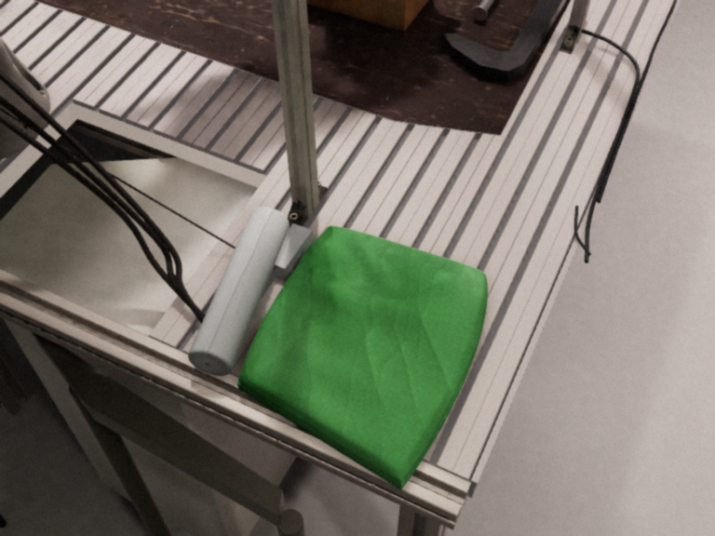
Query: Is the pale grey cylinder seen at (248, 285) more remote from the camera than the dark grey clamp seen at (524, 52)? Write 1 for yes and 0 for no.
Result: 0
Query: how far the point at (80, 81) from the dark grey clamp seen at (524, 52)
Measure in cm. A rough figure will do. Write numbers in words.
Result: Sixty-two centimetres
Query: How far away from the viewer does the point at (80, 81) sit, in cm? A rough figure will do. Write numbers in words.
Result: One hundred twenty centimetres
